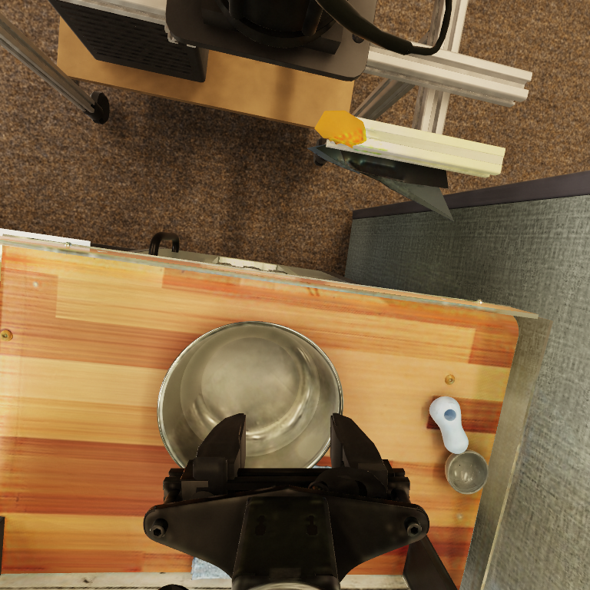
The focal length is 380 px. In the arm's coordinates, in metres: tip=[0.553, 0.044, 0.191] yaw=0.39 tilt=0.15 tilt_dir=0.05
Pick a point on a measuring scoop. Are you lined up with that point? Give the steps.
Measuring scoop: at (459, 475)
Spot straight below the gripper: (273, 374)
Gap right in the picture ≈ 0.156 m
Gap up in the picture ≈ -0.097 m
Picture right, in the arm's axes = (cos(yaw), sin(yaw)) = (cos(0.39), sin(0.39)) = (0.925, 0.380)
Picture up, in the arm's axes = (-sin(yaw), cos(yaw)) = (-0.380, 0.925)
Move = gap right · picture right + gap up · picture up = 0.156 · (0.925, 0.380) + (-0.097) · (-0.380, 0.925) = (0.181, -0.030) m
Goal = tip + move = (0.553, 0.044) + (0.181, -0.030) = (0.734, 0.014) m
Length of the move = √(0.181² + (-0.030)²) = 0.183 m
Lined up (within 0.02 m)? 0.183 ≥ 0.02, so no
